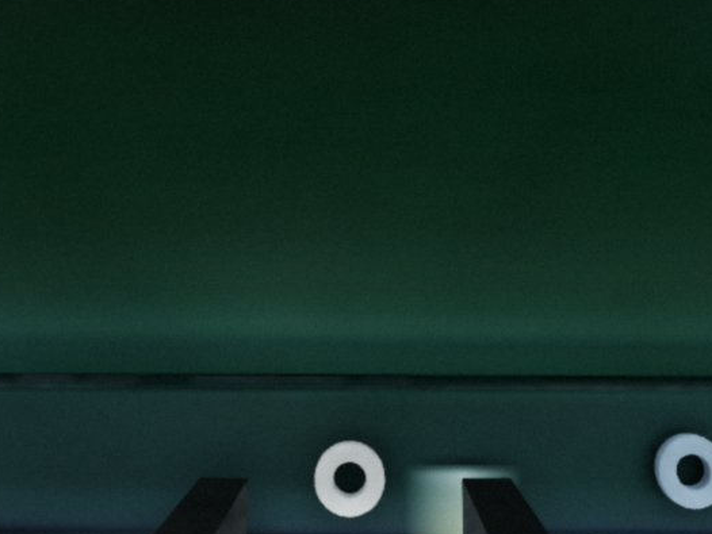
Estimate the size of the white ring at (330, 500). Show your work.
Actual span: about 1.4 cm
Edges: (349, 441), (349, 516)
Apparent span = 516 - 441 = 75 px
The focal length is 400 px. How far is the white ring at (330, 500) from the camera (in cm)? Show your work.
Depth = focal length * actual span / apparent span = 400 * 1.4 / 75 = 7.5 cm
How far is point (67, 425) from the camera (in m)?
0.084
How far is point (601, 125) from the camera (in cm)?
9.9
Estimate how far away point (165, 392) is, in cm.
8.5
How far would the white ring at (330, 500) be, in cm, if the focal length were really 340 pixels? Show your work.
Depth = focal length * actual span / apparent span = 340 * 1.4 / 75 = 6.3 cm
